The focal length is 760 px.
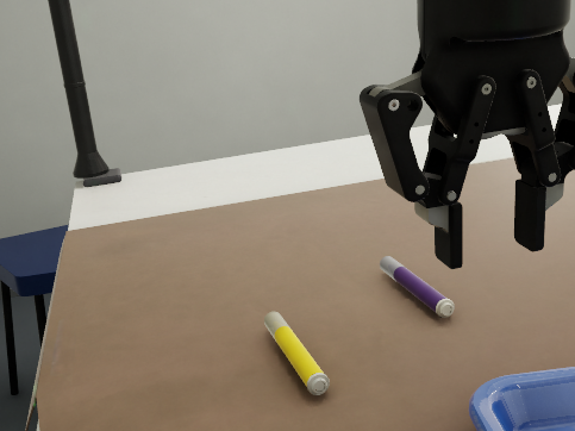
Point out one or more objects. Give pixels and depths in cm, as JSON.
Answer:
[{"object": "purple pen", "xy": [408, 276], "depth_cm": 70.7}, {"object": "blue seat", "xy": [18, 270], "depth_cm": 179.6}, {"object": "yellow pen", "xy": [288, 341], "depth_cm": 60.9}]

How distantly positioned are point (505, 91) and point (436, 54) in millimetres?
44

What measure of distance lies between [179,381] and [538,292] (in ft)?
1.077

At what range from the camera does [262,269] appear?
0.810 m

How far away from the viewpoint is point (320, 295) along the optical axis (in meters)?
0.728

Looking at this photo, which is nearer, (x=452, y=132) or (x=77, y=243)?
(x=452, y=132)

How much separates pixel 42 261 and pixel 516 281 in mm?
1393

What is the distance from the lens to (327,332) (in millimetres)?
651

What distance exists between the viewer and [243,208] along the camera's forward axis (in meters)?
1.034

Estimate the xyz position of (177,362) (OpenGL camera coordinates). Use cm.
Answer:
(-9.1, -12.2, -63.0)

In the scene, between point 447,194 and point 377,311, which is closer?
point 447,194

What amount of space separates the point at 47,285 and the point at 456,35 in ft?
5.140

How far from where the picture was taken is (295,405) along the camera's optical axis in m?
0.547

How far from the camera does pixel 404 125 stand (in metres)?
0.371

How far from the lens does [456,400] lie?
20.86 inches

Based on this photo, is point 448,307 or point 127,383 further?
point 448,307

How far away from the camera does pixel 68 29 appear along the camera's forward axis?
1.206m

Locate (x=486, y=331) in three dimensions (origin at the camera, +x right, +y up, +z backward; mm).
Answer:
(163, -95, -622)
